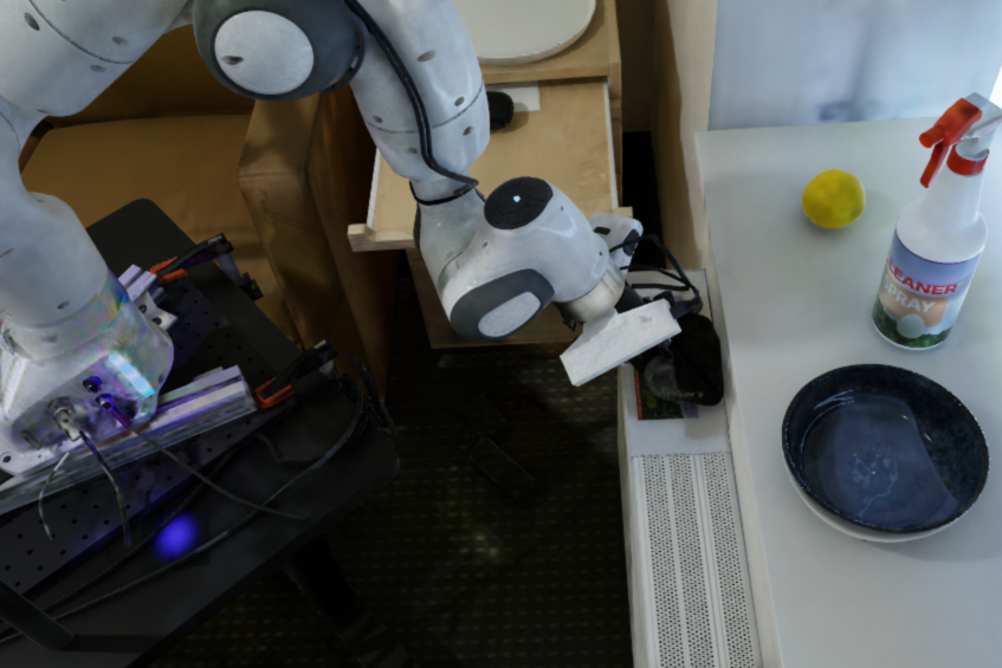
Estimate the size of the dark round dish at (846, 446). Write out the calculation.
Actual size ≈ 18.8 cm
Opposite edges: (781, 453), (988, 453)
Size in pixels = 988 - 781 = 207 px
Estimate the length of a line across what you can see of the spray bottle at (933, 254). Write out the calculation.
Actual size ≈ 8.3 cm
Opposite edges: (892, 241), (975, 268)
Size in pixels = √((975 - 892)² + (268 - 241)²) = 87 px
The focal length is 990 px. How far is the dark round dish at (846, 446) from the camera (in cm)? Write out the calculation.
Depth = focal length × actual size / size in pixels = 990 × 18.8 / 207 = 89.9 cm
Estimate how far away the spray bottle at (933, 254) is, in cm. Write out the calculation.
Depth = focal length × actual size / size in pixels = 990 × 8.3 / 87 = 94.4 cm
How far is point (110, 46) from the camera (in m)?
0.742
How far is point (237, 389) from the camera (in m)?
1.085
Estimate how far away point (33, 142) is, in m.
1.996
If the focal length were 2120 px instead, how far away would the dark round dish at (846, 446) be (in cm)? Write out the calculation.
Depth = focal length × actual size / size in pixels = 2120 × 18.8 / 207 = 192.5 cm
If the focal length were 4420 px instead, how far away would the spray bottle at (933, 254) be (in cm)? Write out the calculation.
Depth = focal length × actual size / size in pixels = 4420 × 8.3 / 87 = 421.7 cm
